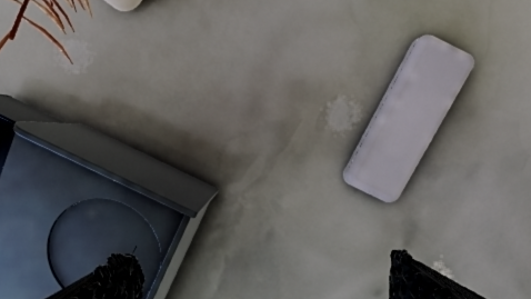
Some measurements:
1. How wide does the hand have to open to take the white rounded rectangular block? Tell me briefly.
That'd be about 5.0 centimetres.
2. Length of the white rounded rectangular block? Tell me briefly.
close to 13.2 centimetres
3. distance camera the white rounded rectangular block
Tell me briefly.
About 23.4 centimetres from the camera.
